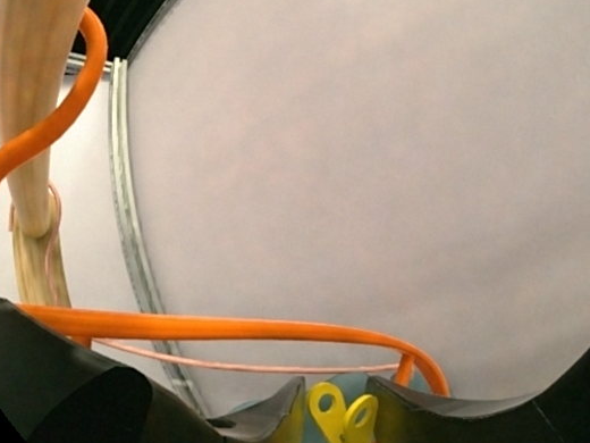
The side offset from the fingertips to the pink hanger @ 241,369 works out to five centimetres to the left.
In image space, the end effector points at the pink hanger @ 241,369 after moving down.
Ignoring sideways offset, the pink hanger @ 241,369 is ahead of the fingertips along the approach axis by two centimetres.
